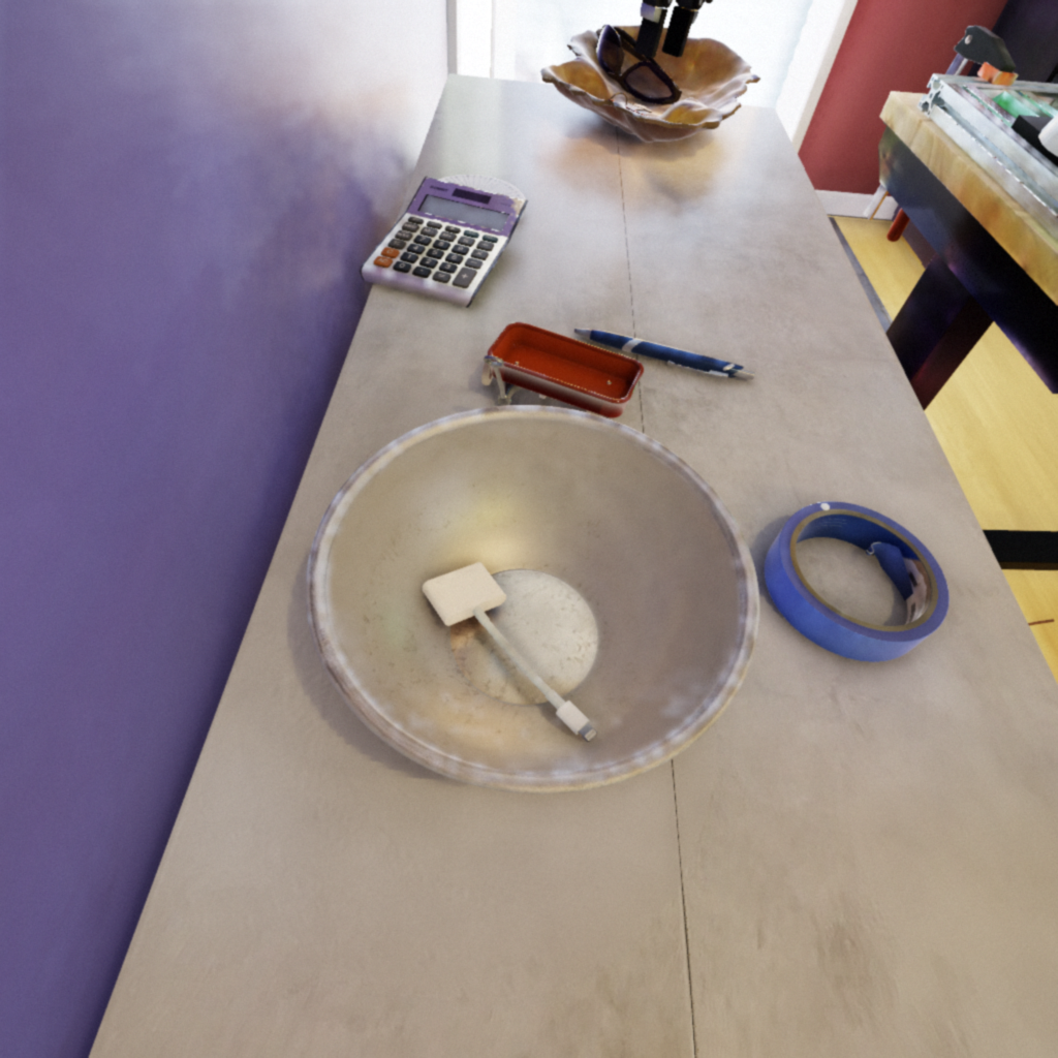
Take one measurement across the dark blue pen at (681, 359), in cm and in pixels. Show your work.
Physical span ≈ 14.3 cm
Opposite edges: (574, 331), (752, 378)
Apparent span = √((752 - 574)² + (378 - 331)²) = 184 px
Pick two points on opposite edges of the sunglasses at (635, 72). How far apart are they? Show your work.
Physical span ≈ 12.3 cm
Opposite edges: (599, 34), (666, 104)
Apparent span = √((666 - 599)² + (104 - 34)²) = 97 px
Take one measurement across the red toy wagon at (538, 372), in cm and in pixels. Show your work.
Physical span ≈ 9.5 cm
Opposite edges: (486, 355), (627, 402)
Apparent span = √((627 - 486)² + (402 - 355)²) = 149 px
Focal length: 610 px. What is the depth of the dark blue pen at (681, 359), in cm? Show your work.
Distance from the camera = focal length · physical span / apparent span = 610 · 14.3 / 184 = 47.4 cm
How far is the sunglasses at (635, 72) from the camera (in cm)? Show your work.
Distance from the camera = focal length · physical span / apparent span = 610 · 12.3 / 97 = 77.4 cm
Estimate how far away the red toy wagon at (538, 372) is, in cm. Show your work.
Distance from the camera = focal length · physical span / apparent span = 610 · 9.5 / 149 = 38.9 cm
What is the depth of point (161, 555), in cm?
25.7
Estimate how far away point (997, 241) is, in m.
0.664
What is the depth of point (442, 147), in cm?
68.4
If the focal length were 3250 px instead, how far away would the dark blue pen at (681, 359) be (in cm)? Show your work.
Distance from the camera = focal length · physical span / apparent span = 3250 · 14.3 / 184 = 252.6 cm
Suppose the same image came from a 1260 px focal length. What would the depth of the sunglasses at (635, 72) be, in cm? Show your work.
Distance from the camera = focal length · physical span / apparent span = 1260 · 12.3 / 97 = 159.8 cm
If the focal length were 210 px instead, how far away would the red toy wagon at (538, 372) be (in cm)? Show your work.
Distance from the camera = focal length · physical span / apparent span = 210 · 9.5 / 149 = 13.4 cm
